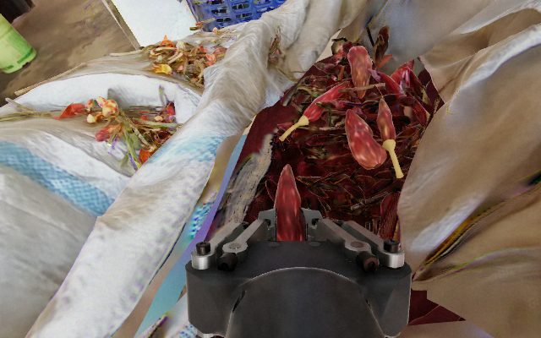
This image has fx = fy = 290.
(1) With a tolerance of 4 centimetres, is the gripper pointed at the thin dried red chili at column 315, row 111?
Solution: nope
(2) With a tolerance of 5 centimetres, is the gripper pointed at the dried red chili at column 357, row 128?
Solution: nope
(3) depth from camera for the dried red chili at column 357, row 128
I need it in cm. No need to be exact. Number only.
Solution: 26
(4) From the fingertips, how far forward (along the gripper axis) is the thin dried red chili at column 315, row 111 (cm)? No need to be exact. Number only.
Solution: 7
